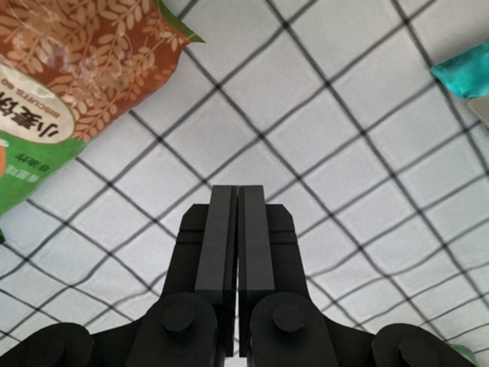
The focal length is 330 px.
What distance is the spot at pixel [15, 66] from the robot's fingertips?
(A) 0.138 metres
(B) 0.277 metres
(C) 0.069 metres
A
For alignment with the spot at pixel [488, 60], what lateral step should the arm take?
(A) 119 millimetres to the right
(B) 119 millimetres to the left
A
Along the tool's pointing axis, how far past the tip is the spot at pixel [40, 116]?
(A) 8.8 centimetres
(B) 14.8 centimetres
A
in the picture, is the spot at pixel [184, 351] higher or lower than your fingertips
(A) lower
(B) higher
A
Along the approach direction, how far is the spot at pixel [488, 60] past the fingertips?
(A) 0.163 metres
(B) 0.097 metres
B
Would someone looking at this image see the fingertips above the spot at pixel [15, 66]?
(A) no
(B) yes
A
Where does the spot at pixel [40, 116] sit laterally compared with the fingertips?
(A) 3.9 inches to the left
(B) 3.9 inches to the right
A
